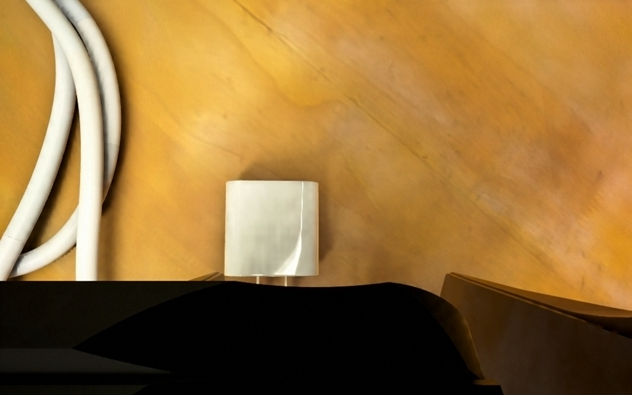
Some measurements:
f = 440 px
How much deeper does point (389, 118) sit in the image than the white charging adapter at pixel (271, 213) (millimetres)?
Roughly 37 millimeters.

Next: depth of point (463, 95) minus depth of point (52, 306). Measure in millimetres.
Roughly 218 millimeters.

Tell me the distance between the camera and point (105, 193). Measure in millimetres.
Roughly 205 millimeters.

distance from point (54, 159) to the white charging adapter at pixel (271, 213) (millimetres)?
Roughly 105 millimeters.

How far from the camera would you say point (54, 159) is (millimetres)?
Roughly 203 millimeters.

Distance of point (267, 76) from the lens (millimetres)?
Roughly 227 millimeters.

Work out how far point (49, 179) is from the camera's viewpoint. Measure in millimetres.
Roughly 201 millimeters.

